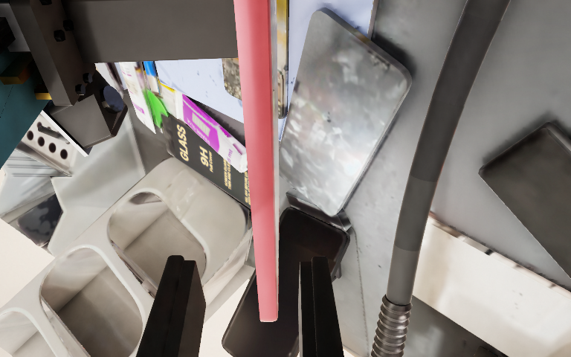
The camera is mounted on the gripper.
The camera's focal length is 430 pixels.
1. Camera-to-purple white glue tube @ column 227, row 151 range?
~16.2in
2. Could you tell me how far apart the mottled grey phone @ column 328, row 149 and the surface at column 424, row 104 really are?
~3.3in
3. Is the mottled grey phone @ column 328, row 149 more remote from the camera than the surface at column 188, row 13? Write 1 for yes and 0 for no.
1
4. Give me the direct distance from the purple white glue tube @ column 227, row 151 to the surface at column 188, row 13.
~10.4in
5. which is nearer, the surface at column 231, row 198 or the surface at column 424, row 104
the surface at column 424, row 104
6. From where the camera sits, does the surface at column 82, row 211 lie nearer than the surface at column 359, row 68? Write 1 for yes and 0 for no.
0
